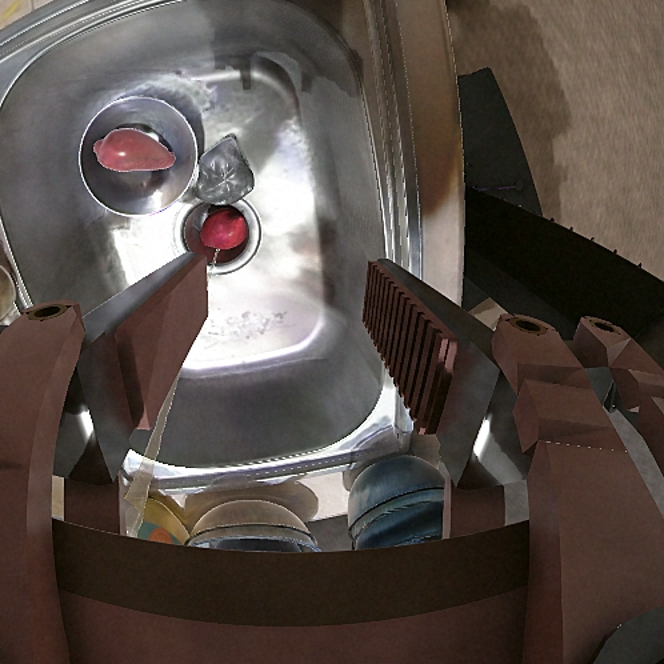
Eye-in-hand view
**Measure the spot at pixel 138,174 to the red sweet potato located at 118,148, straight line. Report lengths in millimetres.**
Approximately 62 millimetres.

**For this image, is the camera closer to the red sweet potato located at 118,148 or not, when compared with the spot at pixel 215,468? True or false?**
True.

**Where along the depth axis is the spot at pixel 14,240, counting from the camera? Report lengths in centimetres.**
Approximately 21.4 centimetres.

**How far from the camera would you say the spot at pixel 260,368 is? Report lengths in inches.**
Approximately 20.0 inches.

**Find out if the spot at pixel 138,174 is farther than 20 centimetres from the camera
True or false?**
True.

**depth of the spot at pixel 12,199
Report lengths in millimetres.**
Approximately 206 millimetres.

